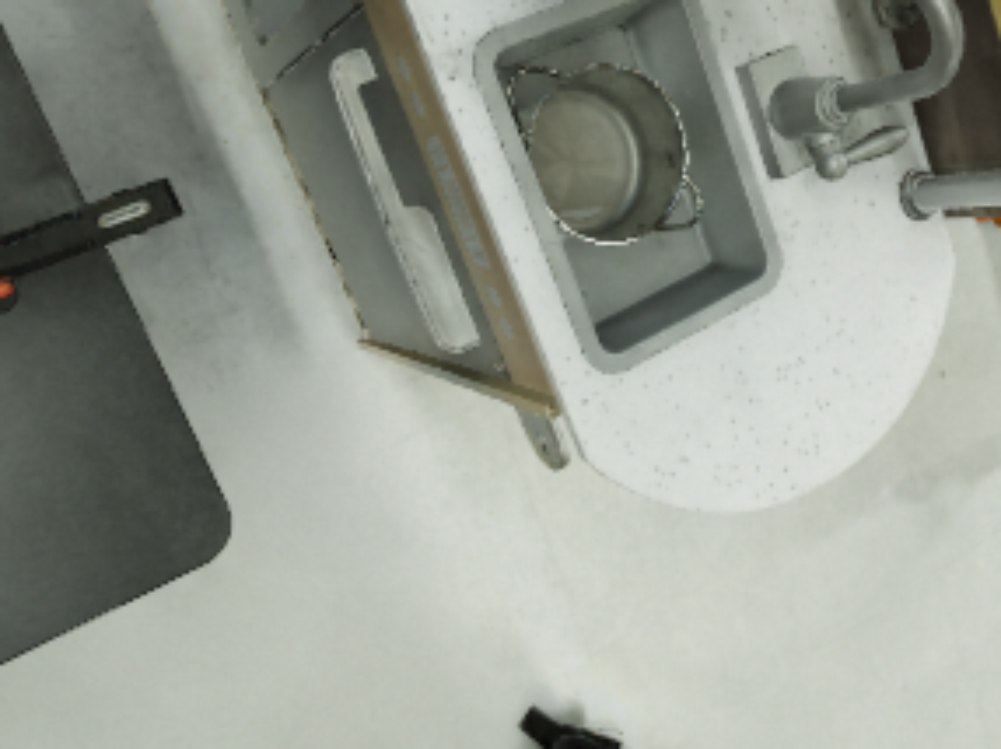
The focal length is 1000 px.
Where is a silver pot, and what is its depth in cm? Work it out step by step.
Pixel: (586, 141)
Opposite edges: (584, 66), (628, 244)
Span in pixels = sqrt((628 - 584)^2 + (244 - 66)^2) = 183 px
Real span: about 13.0 cm
Distance from the camera = focal length * real span / span in pixels = 1000 * 13.0 / 183 = 71.0 cm
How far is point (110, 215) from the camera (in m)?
0.398
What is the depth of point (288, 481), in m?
1.171
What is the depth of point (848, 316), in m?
0.818
